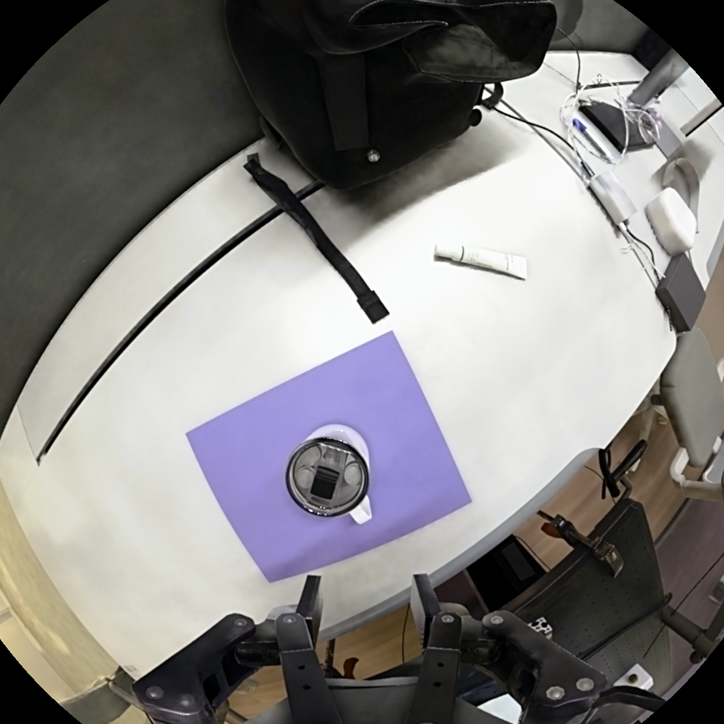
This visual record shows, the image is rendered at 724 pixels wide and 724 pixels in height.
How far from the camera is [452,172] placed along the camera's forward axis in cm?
41.9

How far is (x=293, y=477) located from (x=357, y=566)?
205 mm

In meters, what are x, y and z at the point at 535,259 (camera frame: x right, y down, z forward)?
(0.265, -0.159, 0.406)

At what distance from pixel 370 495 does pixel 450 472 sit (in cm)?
11.0

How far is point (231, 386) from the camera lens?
0.398 metres

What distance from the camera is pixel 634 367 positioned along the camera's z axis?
391 mm

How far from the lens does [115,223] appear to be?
0.369 metres

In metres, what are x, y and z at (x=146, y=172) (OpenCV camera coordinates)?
(-0.334, -0.298, 0.337)

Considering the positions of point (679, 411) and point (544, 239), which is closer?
point (544, 239)

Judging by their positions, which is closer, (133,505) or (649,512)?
(133,505)

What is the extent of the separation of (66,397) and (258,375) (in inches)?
17.11

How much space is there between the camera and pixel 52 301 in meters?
0.363

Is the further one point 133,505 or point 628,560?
point 133,505

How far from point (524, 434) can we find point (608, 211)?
448 mm

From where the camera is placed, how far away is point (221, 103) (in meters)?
0.317

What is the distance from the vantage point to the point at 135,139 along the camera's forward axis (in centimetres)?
27.2

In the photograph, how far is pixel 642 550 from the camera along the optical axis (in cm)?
27.2
